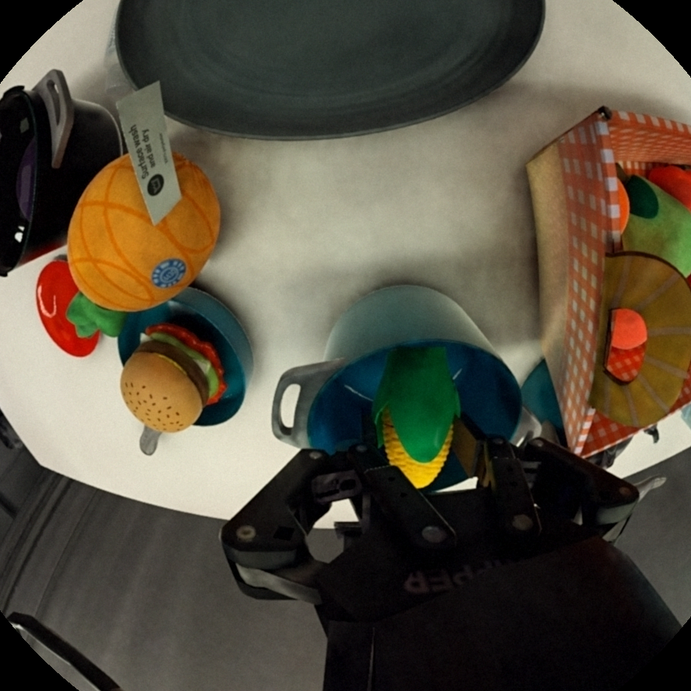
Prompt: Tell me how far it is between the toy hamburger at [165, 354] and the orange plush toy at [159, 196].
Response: 0.108 meters.

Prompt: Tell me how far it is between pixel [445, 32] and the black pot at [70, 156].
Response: 0.220 meters.

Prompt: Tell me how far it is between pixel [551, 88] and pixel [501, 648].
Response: 0.251 meters.

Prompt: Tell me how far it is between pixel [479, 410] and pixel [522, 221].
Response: 0.129 meters.

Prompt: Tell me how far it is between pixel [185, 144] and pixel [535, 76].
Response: 0.230 meters.

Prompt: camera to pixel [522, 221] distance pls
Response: 0.161 meters.

